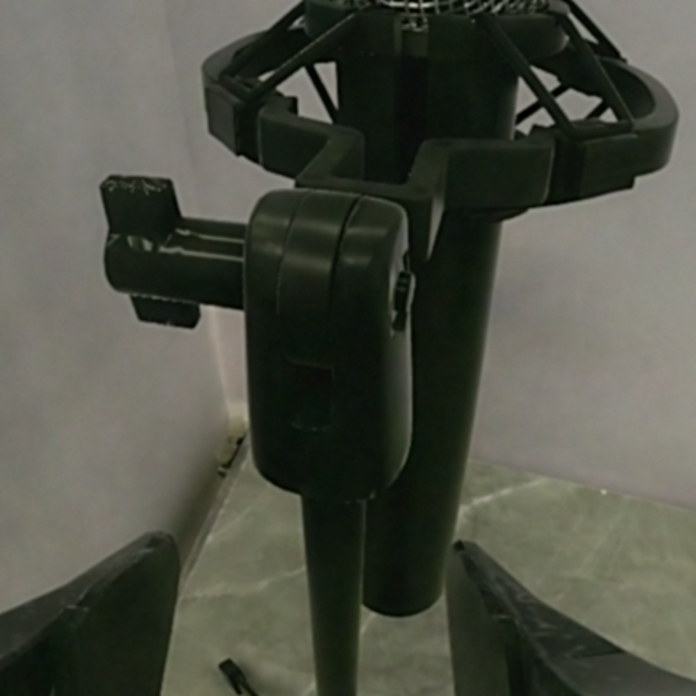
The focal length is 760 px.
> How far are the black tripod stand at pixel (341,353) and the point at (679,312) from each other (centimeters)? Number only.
33.2
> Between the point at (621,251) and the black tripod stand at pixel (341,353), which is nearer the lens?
black tripod stand at pixel (341,353)
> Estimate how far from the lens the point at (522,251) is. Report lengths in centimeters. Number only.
37.7
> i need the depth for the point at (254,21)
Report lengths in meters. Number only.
0.336
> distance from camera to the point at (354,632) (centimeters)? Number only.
13.8
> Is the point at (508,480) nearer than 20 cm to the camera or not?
no
